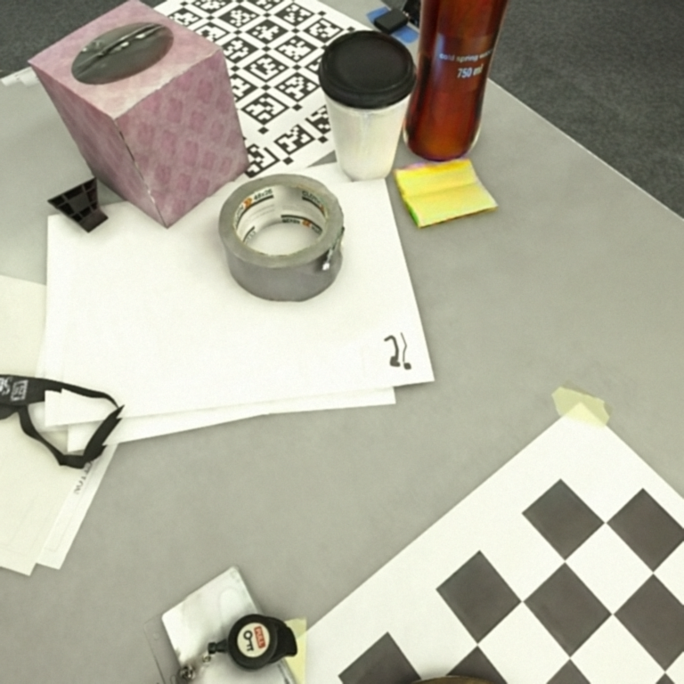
[INFO] estimated 3D distance, the white paper sheets at x=128, y=322 to the white paper cup at x=359, y=157: 10 in.
[INFO] the white paper sheets at x=128, y=322 depth: 19 in.
[INFO] the pink tissue box at x=155, y=157 depth from viewpoint: 18 in.
[INFO] distance from camera to the white paper cup at x=359, y=157: 20 in.
[INFO] closer to viewer the yellow sticky notes at x=426, y=199 vs the badge holder at x=225, y=608: The badge holder.
[INFO] real distance the surface at x=408, y=253 to the badge holder at x=225, y=608: 13 in.
[INFO] estimated 3D distance, the paper sheet at x=142, y=430 to the grey duct tape roll at x=327, y=255: 8 in.
[INFO] measured distance the pink tissue box at x=155, y=157 to the surface at x=328, y=158: 7 in.
